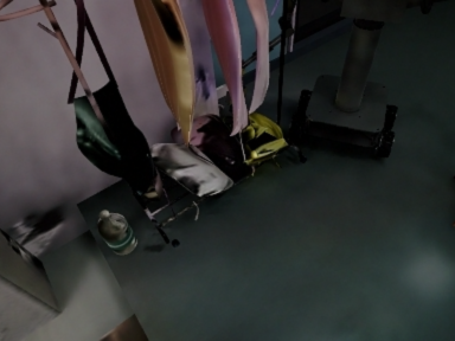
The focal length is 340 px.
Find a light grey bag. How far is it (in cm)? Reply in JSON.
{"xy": [170, 158], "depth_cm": 187.1}
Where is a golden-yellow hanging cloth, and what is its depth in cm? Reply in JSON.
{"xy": [175, 74], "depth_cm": 129.1}
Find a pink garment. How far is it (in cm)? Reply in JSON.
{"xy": [216, 21], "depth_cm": 148.9}
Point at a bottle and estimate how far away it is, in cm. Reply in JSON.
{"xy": [110, 227], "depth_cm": 174.4}
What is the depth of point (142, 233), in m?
2.03
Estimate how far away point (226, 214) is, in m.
2.08
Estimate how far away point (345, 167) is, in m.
2.26
